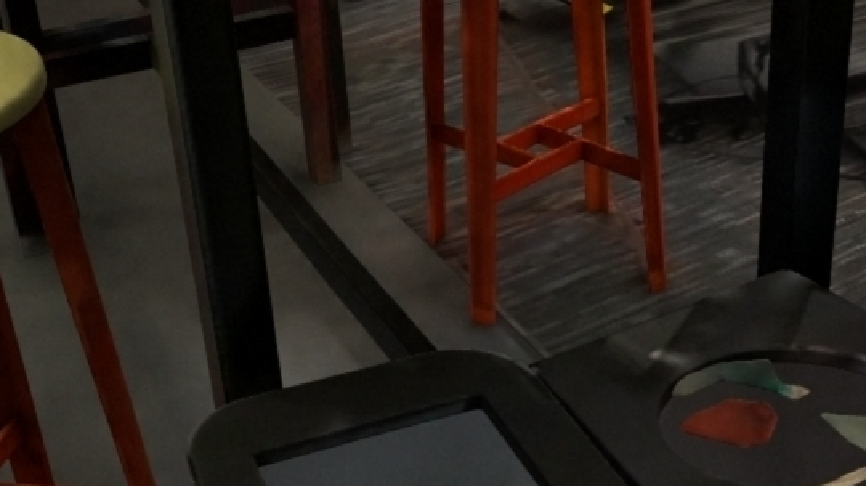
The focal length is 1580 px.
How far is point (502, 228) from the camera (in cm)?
262.8
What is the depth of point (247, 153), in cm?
115.2
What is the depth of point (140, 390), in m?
2.287
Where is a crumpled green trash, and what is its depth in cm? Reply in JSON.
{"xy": [765, 369], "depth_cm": 123.6}
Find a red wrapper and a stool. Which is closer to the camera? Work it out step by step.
Red wrapper: at (759, 421), depth ≈ 120.7 cm
Stool: at (473, 37), depth ≈ 216.3 cm
Depths: 120.7 < 216.3
Closer: red wrapper
